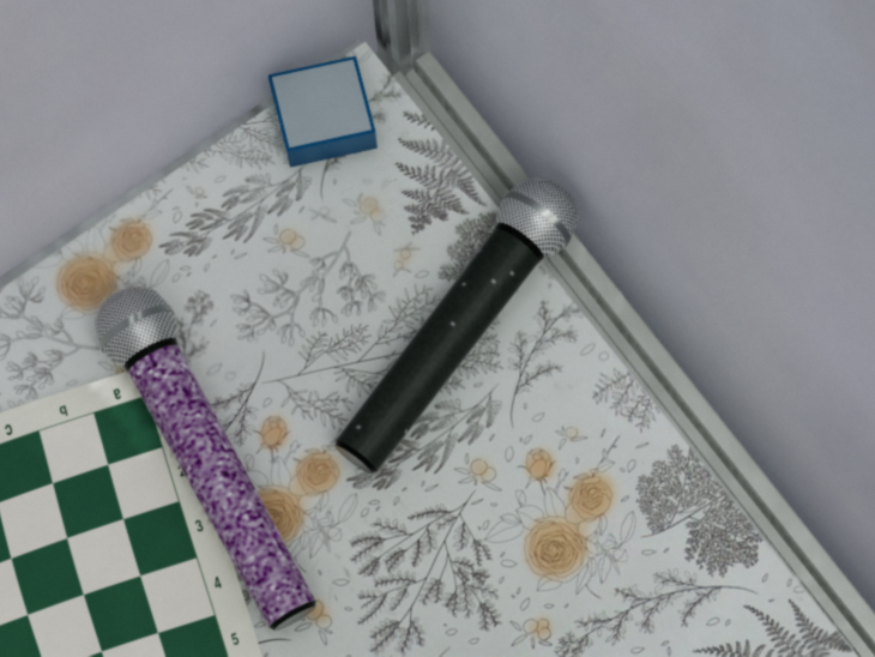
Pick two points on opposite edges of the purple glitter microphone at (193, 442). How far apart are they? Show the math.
True span: about 24.1 cm
Edges: (118, 291), (285, 626)
Span in pixels = sqrt((285 - 118)^2 + (626 - 291)^2) = 374 px
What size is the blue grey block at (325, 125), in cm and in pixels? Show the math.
True span: about 6.5 cm
Edges: (313, 65), (333, 158)
Span in pixels = sqrt((333 - 313)^2 + (158 - 65)^2) = 95 px
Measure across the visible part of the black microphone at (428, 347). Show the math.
True span: about 22.9 cm
Edges: (340, 454), (563, 187)
Span in pixels = sqrt((563 - 340)^2 + (454 - 187)^2) = 348 px
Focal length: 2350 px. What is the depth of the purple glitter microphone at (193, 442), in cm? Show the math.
Depth = focal length * true span / span in pixels = 2350 * 24.1 / 374 = 151.4 cm
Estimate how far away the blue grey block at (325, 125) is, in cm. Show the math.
Depth = focal length * true span / span in pixels = 2350 * 6.5 / 95 = 160.8 cm
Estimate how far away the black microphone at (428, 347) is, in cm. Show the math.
Depth = focal length * true span / span in pixels = 2350 * 22.9 / 348 = 154.6 cm
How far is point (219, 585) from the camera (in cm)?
150.2
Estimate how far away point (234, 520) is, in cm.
148.2
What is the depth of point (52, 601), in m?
1.498
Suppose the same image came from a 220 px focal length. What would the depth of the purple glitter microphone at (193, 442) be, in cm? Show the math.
Depth = focal length * true span / span in pixels = 220 * 24.1 / 374 = 14.2 cm
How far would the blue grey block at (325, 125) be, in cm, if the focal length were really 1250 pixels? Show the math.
Depth = focal length * true span / span in pixels = 1250 * 6.5 / 95 = 85.5 cm
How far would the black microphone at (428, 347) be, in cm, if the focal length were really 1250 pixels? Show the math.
Depth = focal length * true span / span in pixels = 1250 * 22.9 / 348 = 82.3 cm
